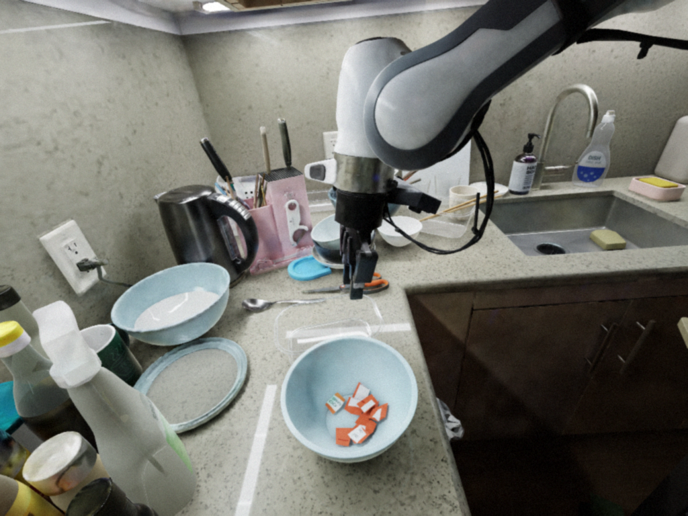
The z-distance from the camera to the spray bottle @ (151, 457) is 12.7 in.
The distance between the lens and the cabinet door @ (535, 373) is 36.8 in.
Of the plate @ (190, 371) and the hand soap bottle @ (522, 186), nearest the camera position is the plate.
